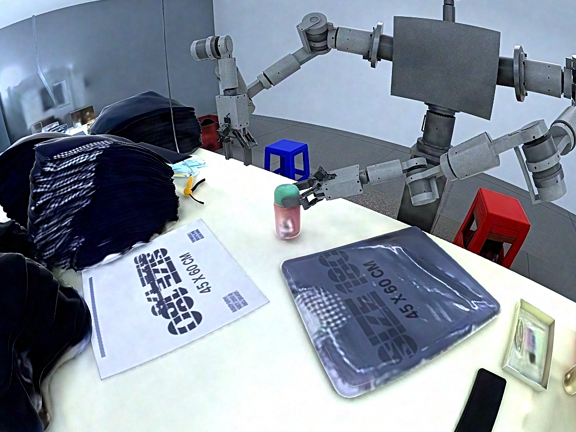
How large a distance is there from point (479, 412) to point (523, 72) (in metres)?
0.801

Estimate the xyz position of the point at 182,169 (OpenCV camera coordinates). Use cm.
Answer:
(-52.2, -23.3, 118.0)

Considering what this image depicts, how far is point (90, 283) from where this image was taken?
581 millimetres

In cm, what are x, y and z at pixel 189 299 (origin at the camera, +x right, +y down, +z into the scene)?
(-23.8, 20.5, 56.7)

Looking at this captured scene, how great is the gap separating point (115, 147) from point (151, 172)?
0.509 feet

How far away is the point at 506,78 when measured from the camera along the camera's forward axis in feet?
1.477

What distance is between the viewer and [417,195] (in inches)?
20.69

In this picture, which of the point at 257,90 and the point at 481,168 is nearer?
the point at 481,168

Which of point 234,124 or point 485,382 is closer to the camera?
point 485,382

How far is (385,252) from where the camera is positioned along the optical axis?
0.654m

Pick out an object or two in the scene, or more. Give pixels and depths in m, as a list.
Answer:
- shallow rectangular tray (533,332): 0.395 m
- blue stool (286,170): 2.392 m
- plastic wrapped garment packet (352,297): 0.538 m

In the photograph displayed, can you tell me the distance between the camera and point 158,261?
67.4cm

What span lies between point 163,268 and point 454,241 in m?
1.979

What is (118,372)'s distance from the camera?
0.385 m

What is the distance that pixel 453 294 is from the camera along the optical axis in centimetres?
51.2

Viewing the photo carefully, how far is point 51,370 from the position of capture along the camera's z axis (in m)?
0.333

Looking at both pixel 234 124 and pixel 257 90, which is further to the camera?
pixel 257 90

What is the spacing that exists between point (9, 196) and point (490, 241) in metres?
2.688
